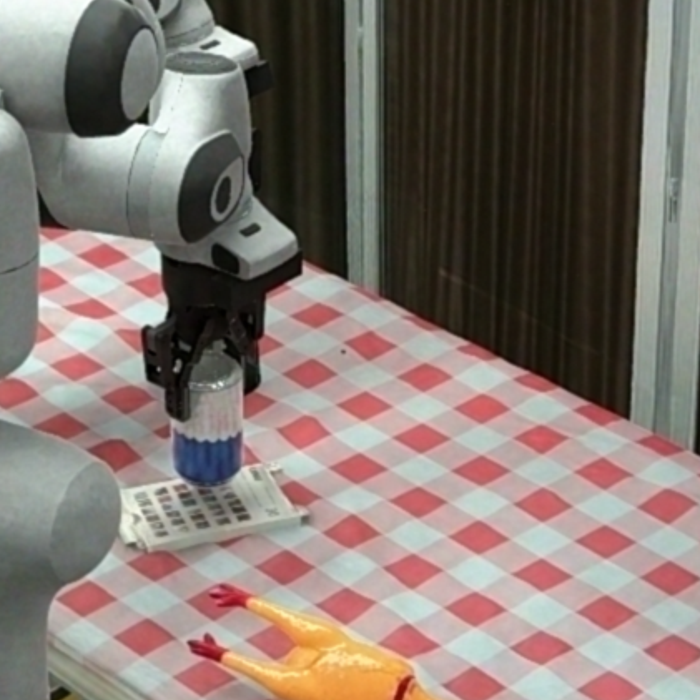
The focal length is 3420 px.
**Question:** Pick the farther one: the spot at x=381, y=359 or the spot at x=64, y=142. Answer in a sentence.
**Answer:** The spot at x=381, y=359 is the more distant one.

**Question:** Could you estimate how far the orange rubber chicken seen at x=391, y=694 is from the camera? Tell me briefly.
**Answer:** Maybe 2.82 m.

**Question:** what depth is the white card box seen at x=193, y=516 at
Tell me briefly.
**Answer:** Looks like 3.11 m.

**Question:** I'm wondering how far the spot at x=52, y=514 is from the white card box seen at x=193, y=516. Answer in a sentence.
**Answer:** I'd say 0.64 m.

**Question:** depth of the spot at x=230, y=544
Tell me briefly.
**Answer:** Depth: 3.09 m.

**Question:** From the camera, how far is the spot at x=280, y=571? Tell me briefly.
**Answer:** Depth: 3.06 m.

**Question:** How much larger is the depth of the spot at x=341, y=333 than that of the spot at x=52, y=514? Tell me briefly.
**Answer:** Something like 0.93 m.

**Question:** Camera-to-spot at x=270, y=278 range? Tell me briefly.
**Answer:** Somewhere near 2.96 m.

